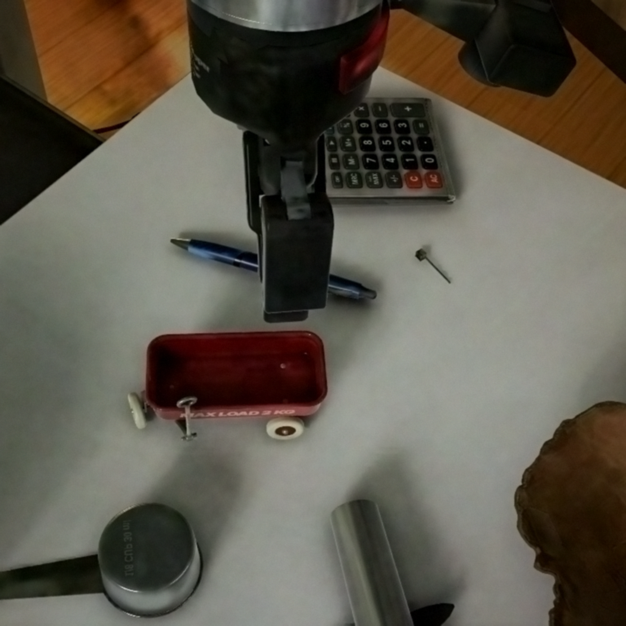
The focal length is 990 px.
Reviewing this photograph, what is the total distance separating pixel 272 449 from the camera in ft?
1.88

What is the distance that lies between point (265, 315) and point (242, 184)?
0.24m

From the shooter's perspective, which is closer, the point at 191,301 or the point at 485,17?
the point at 485,17

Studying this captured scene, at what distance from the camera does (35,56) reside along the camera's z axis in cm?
136.4

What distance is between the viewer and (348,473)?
0.57 m

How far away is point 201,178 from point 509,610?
35.5 centimetres

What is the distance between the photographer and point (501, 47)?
346 mm

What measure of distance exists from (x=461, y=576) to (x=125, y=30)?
160.1 centimetres

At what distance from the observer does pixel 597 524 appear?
52.2 cm

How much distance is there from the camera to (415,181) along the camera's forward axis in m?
0.68

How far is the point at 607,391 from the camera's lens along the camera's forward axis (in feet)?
1.99

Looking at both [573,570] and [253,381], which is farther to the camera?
[253,381]

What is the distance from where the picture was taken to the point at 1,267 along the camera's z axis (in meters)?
0.64

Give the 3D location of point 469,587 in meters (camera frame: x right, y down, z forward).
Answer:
(0.084, 0.147, 0.530)

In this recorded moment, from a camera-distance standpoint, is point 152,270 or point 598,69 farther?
point 598,69

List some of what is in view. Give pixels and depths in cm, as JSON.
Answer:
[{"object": "blue pen", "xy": [209, 249], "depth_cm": 64.3}, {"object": "toy cart", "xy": [211, 385], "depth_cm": 56.6}]

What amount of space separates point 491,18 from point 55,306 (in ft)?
1.20

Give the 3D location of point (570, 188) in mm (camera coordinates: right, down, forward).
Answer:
(184, -89, 706)
